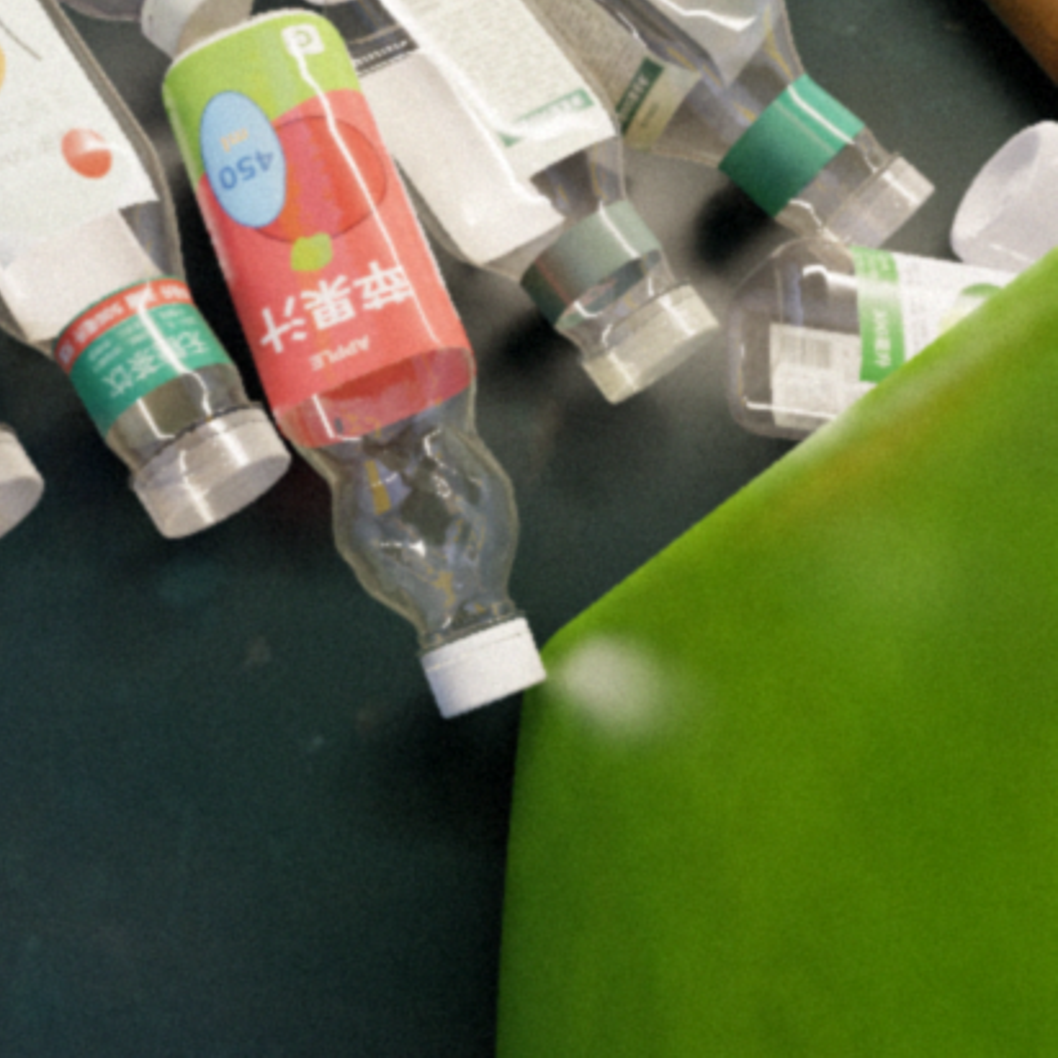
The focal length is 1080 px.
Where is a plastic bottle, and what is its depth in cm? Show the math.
Position in the image: (441, 510)
Opposite edges: (234, 26), (471, 635)
Span in pixels = √((471 − 234)² + (635 − 26)²) = 653 px
Real span ≈ 18.4 cm
Depth = focal length × real span / span in pixels = 1080 × 18.4 / 653 = 30.4 cm
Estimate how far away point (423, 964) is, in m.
0.29
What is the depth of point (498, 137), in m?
0.32
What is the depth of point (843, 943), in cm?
12.6
